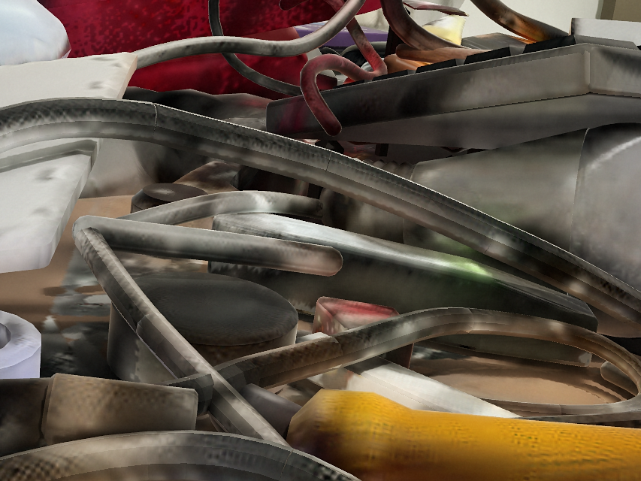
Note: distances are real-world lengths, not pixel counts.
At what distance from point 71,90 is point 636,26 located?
9.33 inches

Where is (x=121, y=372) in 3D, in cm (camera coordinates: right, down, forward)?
(-3.8, 2.5, 19.6)

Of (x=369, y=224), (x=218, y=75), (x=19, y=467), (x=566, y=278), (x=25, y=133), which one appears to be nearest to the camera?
(x=19, y=467)

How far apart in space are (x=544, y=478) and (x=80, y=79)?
0.503 feet

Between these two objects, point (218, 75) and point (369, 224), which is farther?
point (218, 75)

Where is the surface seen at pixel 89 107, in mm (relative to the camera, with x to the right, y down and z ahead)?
(-44, -25, 198)

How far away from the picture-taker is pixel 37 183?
188 millimetres

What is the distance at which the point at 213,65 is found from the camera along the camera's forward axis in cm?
38.7

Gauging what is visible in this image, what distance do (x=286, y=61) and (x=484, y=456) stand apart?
24.7cm

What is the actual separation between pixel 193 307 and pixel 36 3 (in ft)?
0.639

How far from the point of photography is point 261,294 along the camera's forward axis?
0.699 ft

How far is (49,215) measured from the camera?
0.573 ft

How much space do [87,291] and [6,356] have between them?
7.6 centimetres

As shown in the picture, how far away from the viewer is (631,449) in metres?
0.151

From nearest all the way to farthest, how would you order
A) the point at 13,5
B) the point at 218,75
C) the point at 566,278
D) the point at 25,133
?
the point at 25,133, the point at 566,278, the point at 13,5, the point at 218,75

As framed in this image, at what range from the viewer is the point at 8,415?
136mm

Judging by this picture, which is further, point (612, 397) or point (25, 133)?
point (612, 397)

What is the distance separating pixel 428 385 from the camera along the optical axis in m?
0.196

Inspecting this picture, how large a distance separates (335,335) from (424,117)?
0.092 m

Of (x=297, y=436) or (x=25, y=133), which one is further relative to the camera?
(x=25, y=133)

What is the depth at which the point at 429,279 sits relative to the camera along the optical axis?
23.2cm

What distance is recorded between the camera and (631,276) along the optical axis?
0.233 meters

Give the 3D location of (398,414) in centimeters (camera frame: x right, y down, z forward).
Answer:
(1.2, 2.7, 15.7)
